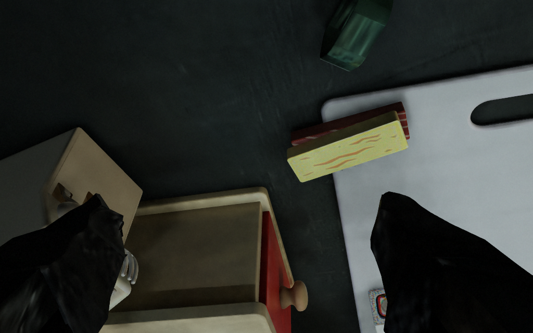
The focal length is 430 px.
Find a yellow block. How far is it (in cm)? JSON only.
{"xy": [337, 155], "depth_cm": 28.3}
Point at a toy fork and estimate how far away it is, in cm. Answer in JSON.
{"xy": [129, 257], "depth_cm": 27.5}
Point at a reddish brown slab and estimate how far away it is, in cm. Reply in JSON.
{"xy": [324, 130], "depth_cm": 28.5}
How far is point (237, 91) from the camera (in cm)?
28.5
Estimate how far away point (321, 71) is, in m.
0.273
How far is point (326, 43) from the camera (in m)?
0.247
